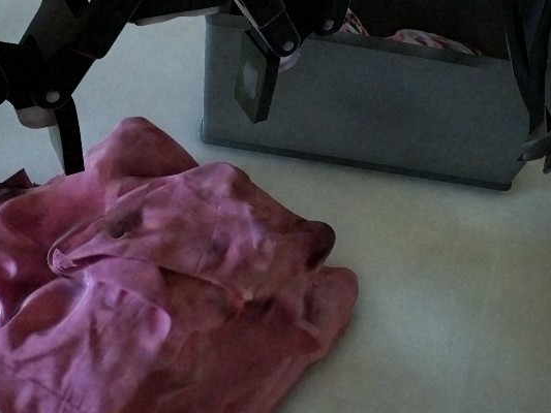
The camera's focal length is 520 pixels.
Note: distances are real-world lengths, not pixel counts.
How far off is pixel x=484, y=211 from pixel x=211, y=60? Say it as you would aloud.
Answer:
twenty-seven centimetres
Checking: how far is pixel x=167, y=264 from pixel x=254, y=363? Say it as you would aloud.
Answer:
eight centimetres
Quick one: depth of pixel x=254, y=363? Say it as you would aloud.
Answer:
thirty centimetres
